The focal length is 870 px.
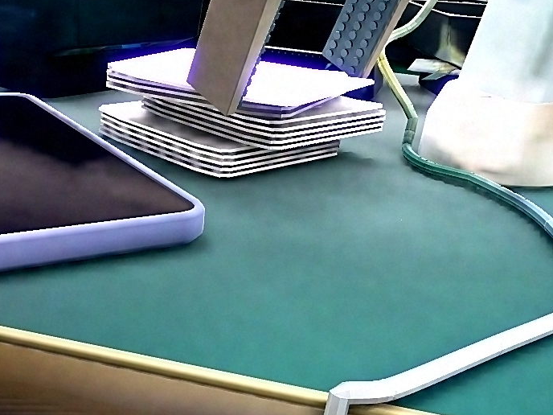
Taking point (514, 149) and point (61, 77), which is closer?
point (514, 149)

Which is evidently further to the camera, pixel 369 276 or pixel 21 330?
pixel 369 276

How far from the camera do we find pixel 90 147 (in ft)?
0.99

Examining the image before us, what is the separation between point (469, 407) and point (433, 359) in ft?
0.07

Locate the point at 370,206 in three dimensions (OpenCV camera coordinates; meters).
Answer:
(0.032, 0.000, 0.299)

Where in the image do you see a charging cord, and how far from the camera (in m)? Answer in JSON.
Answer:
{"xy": [405, 388], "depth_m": 0.175}

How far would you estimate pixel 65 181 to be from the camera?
0.865 ft

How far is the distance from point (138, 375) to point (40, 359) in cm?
2.3

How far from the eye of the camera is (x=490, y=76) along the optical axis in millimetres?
346

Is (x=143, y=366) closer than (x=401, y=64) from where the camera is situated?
Yes

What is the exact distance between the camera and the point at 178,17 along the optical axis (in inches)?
17.36

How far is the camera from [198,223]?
0.25 metres

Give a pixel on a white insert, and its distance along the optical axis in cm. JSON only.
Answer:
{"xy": [277, 78], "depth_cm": 32.4}

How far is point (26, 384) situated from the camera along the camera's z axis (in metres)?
0.19

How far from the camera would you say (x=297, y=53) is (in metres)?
0.48

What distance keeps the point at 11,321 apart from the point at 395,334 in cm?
8.8

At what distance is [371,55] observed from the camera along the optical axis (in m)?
0.33

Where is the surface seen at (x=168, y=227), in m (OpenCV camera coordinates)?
(-0.030, 0.005, 0.241)

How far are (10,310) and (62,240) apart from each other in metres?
0.03
